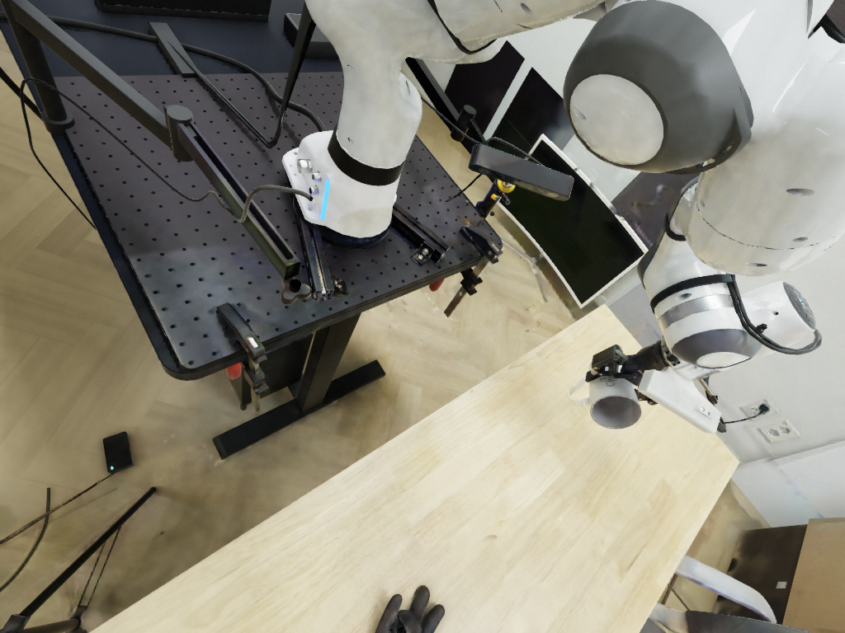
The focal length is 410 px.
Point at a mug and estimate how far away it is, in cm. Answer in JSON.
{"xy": [617, 401], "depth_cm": 79.8}
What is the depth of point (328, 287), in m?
0.645
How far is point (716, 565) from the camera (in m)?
1.670
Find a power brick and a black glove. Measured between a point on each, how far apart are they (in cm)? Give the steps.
Power brick: pixel (115, 454), depth ≈ 111.6 cm
Black glove: pixel (411, 624), depth ≈ 58.8 cm
Gap across the image ≈ 82.0 cm
Depth gap = 111.6 − 58.8 = 52.8 cm
Straight-line distance = √(gap across the image² + depth gap²) = √(82.0² + 52.8²) = 97.5 cm
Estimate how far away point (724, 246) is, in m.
0.345
